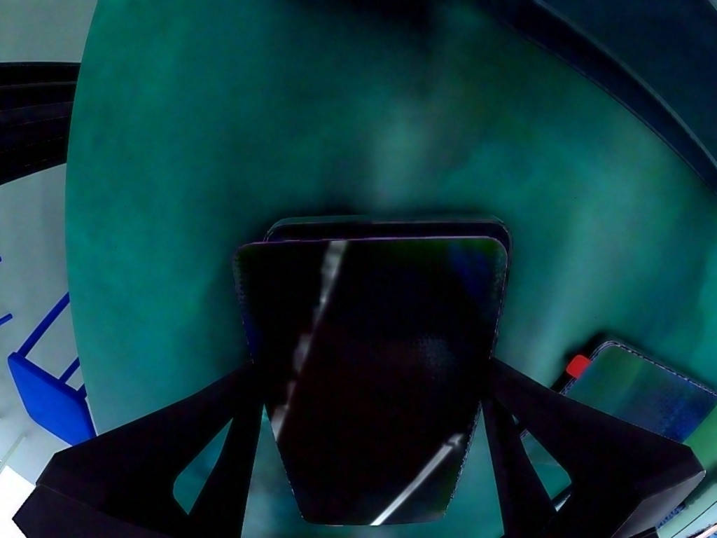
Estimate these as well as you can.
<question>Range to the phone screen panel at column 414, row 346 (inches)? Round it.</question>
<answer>4 inches.</answer>
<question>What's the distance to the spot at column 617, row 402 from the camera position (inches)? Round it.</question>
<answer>It's roughly 5 inches from the lens.</answer>
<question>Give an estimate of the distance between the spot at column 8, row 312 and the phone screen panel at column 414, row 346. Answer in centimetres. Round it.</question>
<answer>Estimated: 198 centimetres.</answer>
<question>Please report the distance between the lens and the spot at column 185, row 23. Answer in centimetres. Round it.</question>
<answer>About 8 centimetres.</answer>
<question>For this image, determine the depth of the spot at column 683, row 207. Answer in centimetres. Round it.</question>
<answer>It's 10 centimetres away.</answer>
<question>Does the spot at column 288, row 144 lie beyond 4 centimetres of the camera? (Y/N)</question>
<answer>Y</answer>
